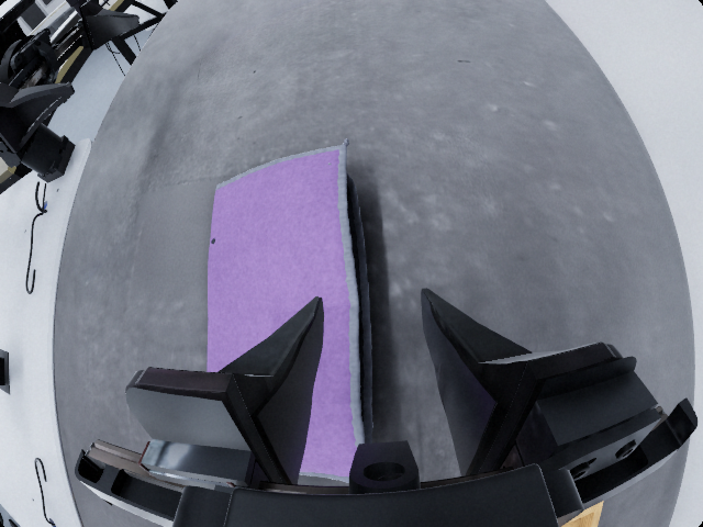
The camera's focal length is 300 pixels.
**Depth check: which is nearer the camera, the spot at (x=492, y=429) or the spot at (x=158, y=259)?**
spot at (x=492, y=429)

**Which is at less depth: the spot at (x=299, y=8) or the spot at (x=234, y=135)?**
spot at (x=234, y=135)

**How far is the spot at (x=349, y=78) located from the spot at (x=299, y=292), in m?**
0.221

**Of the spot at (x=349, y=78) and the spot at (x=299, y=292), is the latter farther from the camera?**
Nope

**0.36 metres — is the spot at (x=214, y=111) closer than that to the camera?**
Yep

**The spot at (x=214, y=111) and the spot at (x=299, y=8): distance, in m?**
0.219

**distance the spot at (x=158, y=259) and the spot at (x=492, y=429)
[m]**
0.268

